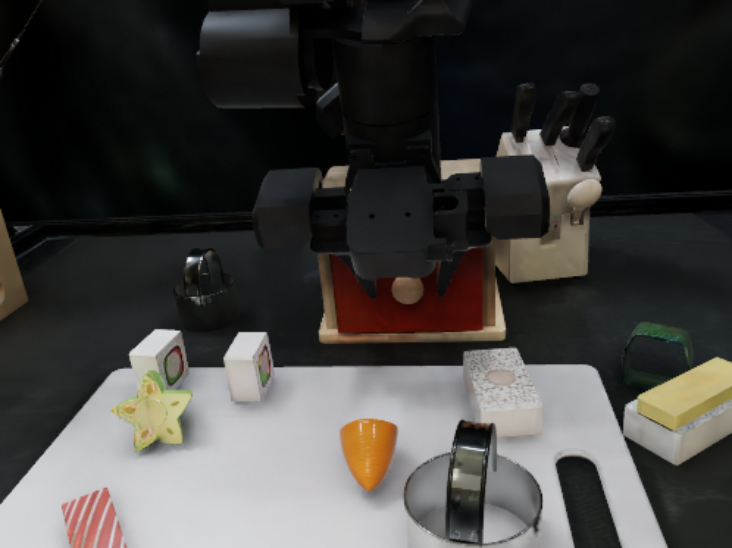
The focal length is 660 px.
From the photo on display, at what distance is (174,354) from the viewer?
1.554 ft

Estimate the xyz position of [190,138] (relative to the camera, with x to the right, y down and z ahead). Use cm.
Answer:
(-21.3, -16.4, 80.2)

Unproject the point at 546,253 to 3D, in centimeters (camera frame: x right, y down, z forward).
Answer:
(16.0, -1.8, 59.6)

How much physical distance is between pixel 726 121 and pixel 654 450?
0.496 m

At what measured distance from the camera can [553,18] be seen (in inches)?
27.99

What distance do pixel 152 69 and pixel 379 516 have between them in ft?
2.020

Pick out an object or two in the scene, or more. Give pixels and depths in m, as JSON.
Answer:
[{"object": "white block", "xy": [499, 387], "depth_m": 0.415}, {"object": "yellow block", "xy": [684, 394], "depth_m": 0.386}]

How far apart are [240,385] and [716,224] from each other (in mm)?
550

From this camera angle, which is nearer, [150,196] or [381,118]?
[381,118]

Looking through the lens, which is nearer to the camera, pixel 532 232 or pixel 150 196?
pixel 532 232

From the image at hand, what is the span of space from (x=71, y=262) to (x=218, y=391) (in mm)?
383

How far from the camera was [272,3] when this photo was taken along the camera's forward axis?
36.6 centimetres

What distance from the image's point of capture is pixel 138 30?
29.76 inches

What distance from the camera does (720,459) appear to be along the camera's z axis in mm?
383

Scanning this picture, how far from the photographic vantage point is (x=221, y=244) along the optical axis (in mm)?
777

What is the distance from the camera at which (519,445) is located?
39.6cm

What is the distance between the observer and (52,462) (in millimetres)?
413
